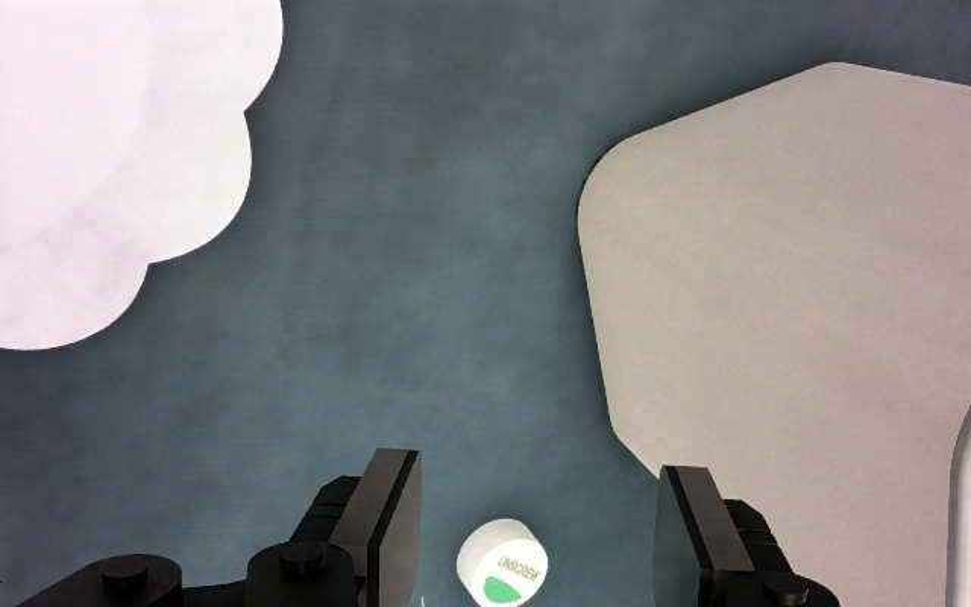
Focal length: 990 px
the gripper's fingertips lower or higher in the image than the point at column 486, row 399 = Lower.
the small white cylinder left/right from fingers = 0.015 meters left.
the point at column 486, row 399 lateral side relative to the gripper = Left.
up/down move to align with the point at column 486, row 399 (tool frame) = 0.037 meters down.
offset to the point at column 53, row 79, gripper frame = 0.113 meters left, then 0.069 meters up, then 0.085 meters forward.
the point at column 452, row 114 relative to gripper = 0.027 meters left, then 0.059 meters up, then 0.155 meters forward.
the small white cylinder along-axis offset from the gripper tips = 0.178 meters.
